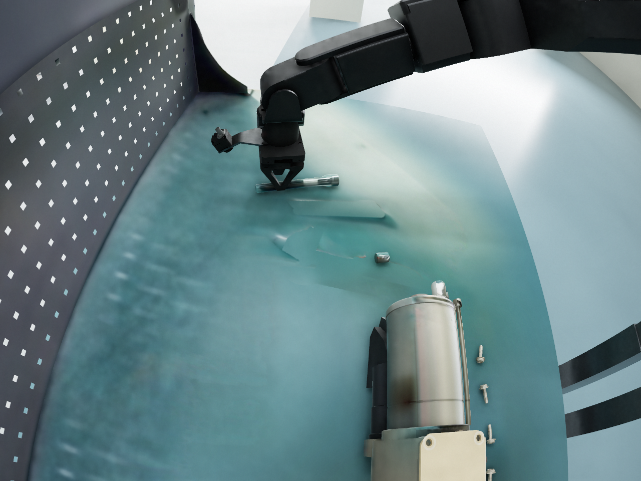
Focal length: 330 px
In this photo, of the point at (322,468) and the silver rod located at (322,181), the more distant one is the silver rod located at (322,181).
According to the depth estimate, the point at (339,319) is 43.5 cm from the camera.
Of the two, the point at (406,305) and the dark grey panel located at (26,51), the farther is the point at (406,305).
